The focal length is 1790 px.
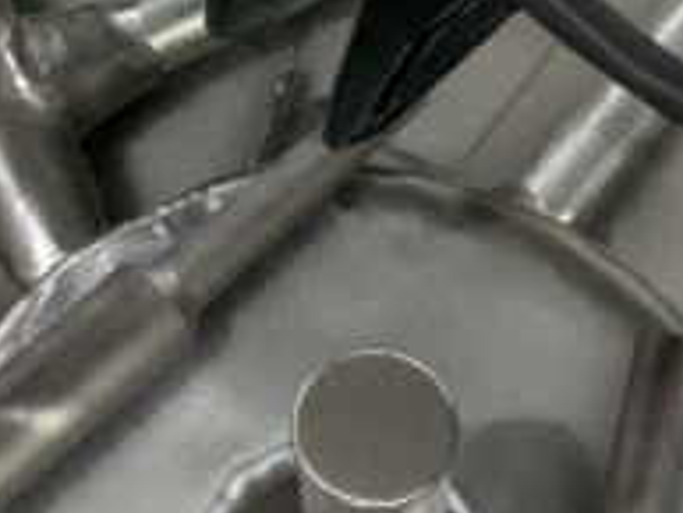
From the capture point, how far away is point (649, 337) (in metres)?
0.310

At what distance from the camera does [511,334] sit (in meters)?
0.321

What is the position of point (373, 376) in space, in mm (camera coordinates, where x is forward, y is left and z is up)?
(263, -5, -18)

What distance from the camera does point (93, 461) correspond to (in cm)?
31.3

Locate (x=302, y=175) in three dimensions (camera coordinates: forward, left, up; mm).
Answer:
(319, 7, 14)

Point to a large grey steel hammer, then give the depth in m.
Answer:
(1,171), 0.508 m

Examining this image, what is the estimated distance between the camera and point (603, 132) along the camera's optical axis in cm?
52.6

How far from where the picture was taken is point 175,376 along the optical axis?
318 mm

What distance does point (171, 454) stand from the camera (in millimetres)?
313

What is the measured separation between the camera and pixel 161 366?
1.018ft

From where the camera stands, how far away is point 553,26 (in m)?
0.169
